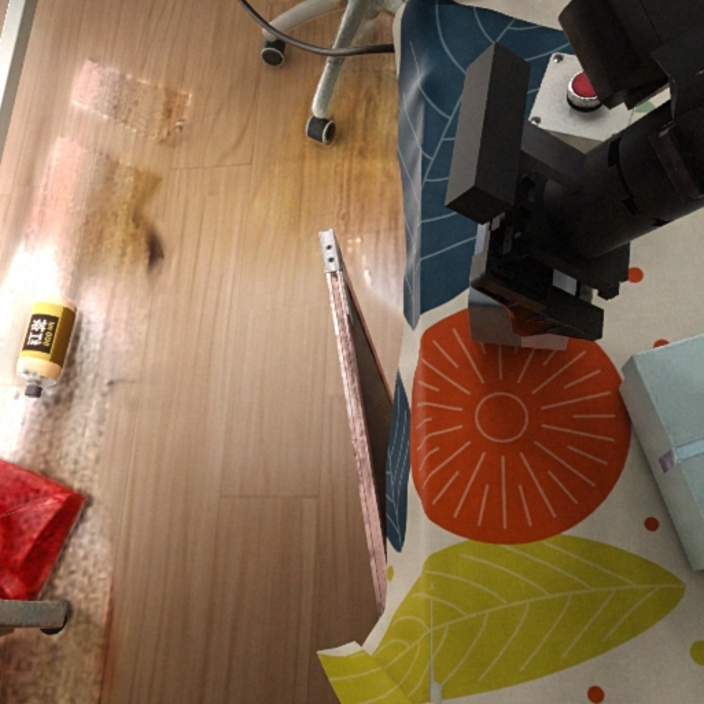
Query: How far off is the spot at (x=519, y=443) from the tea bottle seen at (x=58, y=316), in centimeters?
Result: 120 cm.
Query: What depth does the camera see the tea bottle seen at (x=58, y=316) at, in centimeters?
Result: 148 cm.
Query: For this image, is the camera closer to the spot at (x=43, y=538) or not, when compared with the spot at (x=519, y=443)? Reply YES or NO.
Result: NO.
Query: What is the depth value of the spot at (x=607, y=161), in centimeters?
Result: 37 cm.
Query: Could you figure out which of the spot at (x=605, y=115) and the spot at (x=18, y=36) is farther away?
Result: The spot at (x=18, y=36).
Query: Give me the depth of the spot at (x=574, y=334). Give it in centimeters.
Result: 47 cm.
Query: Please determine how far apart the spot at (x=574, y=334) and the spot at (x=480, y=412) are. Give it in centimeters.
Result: 12 cm.
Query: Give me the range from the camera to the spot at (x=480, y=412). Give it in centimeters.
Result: 55 cm.
